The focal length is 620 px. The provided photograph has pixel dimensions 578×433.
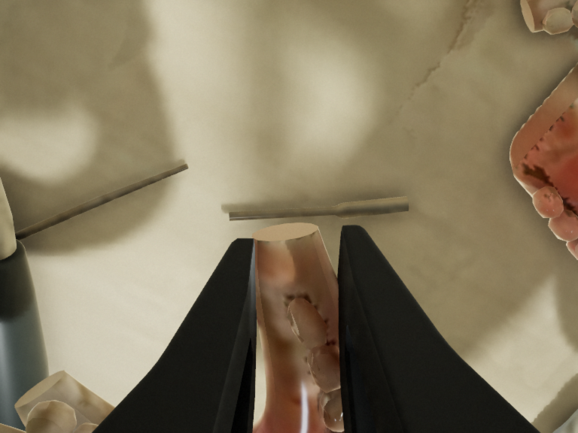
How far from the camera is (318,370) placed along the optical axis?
9.6cm

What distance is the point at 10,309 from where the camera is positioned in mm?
146

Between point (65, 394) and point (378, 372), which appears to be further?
point (65, 394)

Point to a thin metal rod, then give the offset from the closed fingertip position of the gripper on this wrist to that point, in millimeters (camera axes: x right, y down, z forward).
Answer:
(62, 216), offset (-58, -7, 56)

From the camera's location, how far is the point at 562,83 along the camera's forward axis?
14.2 centimetres

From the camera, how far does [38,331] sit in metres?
0.157

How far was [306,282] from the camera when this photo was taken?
3.74 inches

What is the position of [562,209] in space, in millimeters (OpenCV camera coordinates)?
(62, -2, 139)

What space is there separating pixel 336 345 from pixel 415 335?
0.120 ft

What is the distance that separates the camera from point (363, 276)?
76mm

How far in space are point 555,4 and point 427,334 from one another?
3.77 inches

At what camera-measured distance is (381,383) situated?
0.197 feet

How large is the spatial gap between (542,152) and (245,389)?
0.301ft

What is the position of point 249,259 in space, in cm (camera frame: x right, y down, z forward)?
(-0.6, 0.6, 8.7)

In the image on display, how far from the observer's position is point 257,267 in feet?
0.316

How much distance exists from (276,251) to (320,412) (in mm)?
28

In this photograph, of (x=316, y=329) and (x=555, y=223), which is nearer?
(x=316, y=329)

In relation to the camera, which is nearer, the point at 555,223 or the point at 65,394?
the point at 65,394
